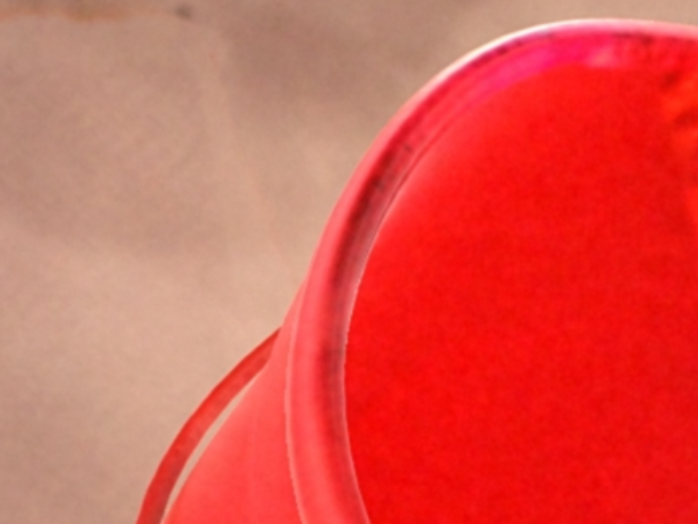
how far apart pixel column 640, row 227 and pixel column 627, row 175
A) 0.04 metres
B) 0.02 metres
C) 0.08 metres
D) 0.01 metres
B)
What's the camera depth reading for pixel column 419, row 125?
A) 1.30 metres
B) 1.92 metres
A)
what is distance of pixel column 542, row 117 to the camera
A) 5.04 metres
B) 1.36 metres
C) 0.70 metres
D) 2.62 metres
B)
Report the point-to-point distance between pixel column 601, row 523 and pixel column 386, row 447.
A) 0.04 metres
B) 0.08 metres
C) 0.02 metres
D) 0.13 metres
B)
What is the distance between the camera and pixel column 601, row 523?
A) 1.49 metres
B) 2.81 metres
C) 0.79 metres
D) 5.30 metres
A)
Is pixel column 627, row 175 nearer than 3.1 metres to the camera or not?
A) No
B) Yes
B)
